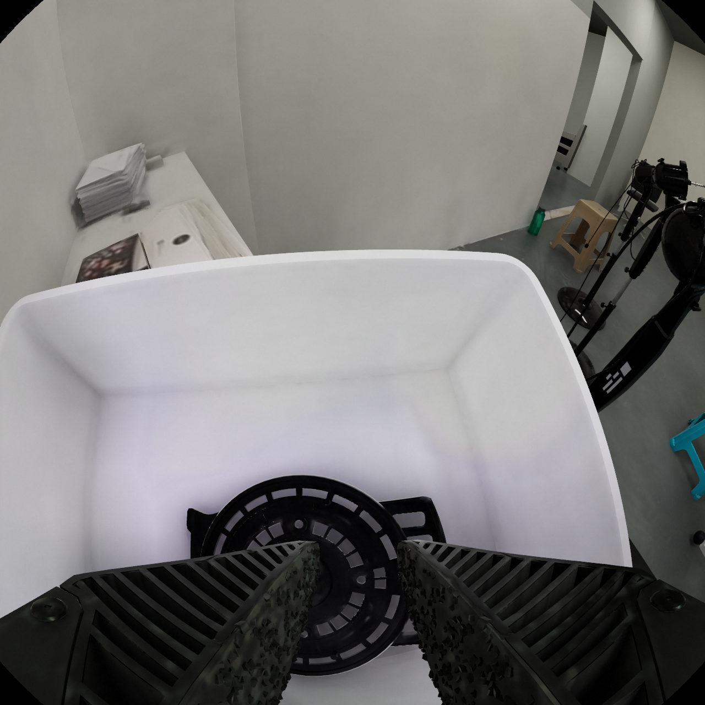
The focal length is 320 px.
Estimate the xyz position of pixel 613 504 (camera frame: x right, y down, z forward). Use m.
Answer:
(0.114, 0.066, 0.097)

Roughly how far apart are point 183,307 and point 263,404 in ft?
0.279

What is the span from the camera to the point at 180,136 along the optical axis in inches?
24.73

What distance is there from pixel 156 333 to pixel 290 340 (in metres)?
0.076

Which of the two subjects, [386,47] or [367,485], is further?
[386,47]

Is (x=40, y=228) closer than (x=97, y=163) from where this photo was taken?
Yes

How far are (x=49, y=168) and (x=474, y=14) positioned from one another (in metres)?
1.644

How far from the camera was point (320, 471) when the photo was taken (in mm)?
183

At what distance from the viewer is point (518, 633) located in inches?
0.89

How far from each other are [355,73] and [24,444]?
1311 millimetres

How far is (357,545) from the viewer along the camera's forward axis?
0.140 meters

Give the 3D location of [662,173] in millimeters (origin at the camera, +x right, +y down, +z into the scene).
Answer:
(1079, -624, 622)

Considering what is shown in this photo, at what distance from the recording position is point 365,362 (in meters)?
0.209

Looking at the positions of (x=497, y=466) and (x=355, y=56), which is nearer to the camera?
(x=497, y=466)

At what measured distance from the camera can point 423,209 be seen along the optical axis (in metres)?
1.586

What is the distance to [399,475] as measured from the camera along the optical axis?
18.6cm

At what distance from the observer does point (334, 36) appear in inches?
28.02
